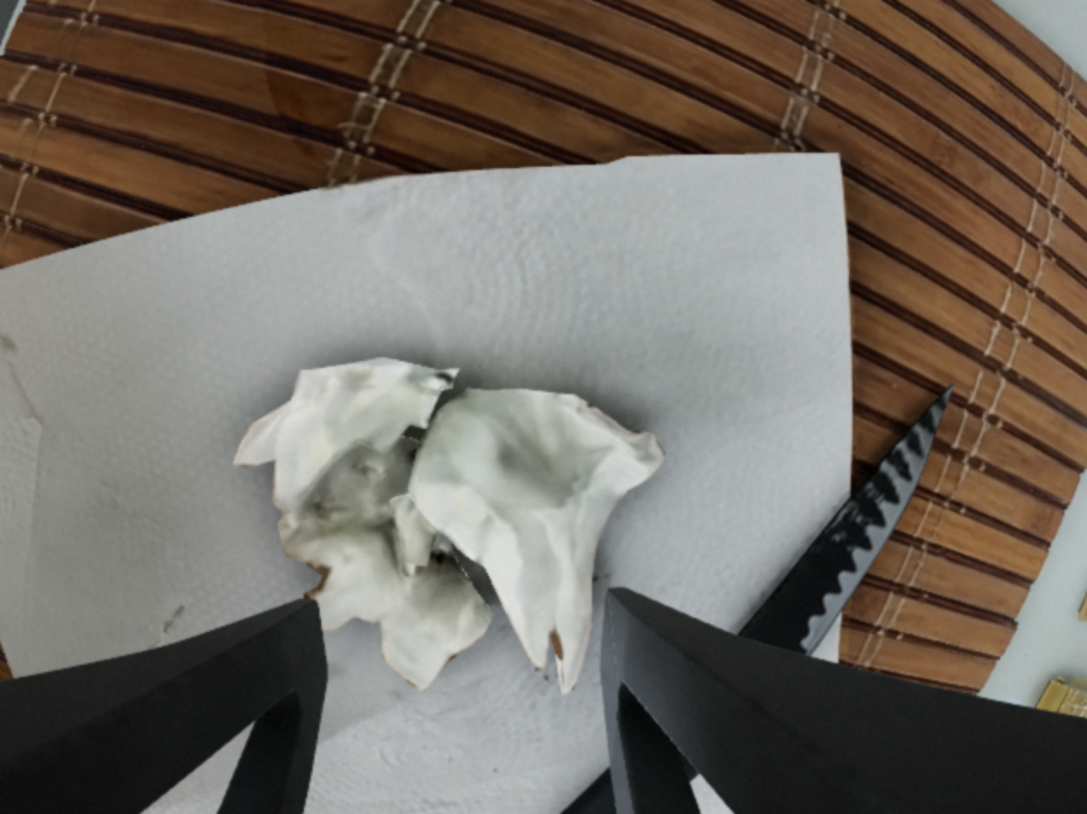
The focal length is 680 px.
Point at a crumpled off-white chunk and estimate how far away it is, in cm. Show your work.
Pixel: (537, 493)
Edges: (241, 443), (591, 579)
Apparent span = sqrt((591 - 241)**2 + (579 - 443)**2) = 375 px
Actual span ~ 7.0 cm
Distance = focal length * actual span / apparent span = 680 * 7.0 / 375 = 12.7 cm
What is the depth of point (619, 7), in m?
0.124
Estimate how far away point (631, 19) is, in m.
0.124
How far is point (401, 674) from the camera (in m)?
0.135
